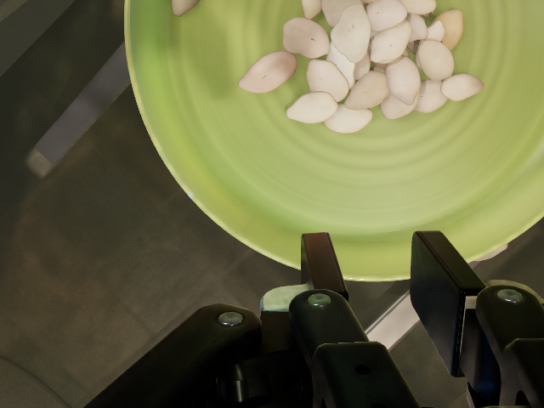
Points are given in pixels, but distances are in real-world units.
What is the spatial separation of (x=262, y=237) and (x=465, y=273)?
105mm

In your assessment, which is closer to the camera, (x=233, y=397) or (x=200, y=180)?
(x=233, y=397)

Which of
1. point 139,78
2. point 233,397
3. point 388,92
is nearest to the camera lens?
point 233,397

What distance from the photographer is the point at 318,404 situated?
10.1 centimetres

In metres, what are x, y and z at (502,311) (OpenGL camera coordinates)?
(0.044, -0.021, -0.117)

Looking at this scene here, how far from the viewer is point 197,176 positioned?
22.9 centimetres

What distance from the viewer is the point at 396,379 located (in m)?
0.090

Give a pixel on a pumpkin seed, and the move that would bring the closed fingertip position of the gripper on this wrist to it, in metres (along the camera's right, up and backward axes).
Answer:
(437, 60), offset (0.036, 0.071, -0.065)

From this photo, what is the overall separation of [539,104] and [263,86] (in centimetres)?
11.1

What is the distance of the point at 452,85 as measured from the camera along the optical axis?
0.782ft

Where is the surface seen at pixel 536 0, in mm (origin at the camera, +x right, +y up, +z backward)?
(103, 79, -239)

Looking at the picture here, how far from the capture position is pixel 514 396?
0.100 m

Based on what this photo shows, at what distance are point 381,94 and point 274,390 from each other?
146 mm

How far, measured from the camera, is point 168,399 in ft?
0.309

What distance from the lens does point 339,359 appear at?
3.74 inches

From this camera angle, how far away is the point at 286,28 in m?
0.228

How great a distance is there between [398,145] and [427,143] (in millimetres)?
12

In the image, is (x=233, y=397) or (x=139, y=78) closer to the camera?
(x=233, y=397)
